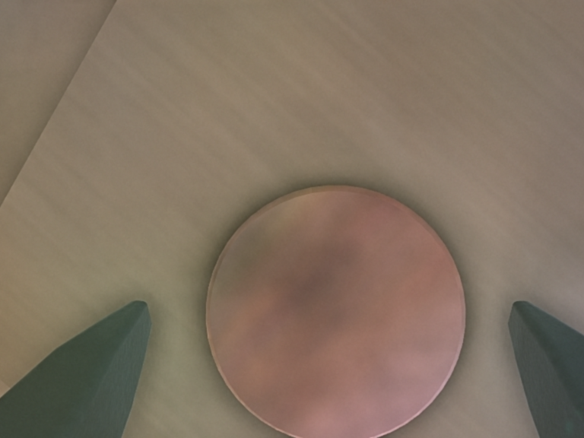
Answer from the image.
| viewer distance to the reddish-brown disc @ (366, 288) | 13 centimetres |
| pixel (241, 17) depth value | 13 centimetres |
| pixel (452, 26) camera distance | 13 centimetres |
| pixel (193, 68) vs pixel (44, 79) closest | pixel (193, 68) |
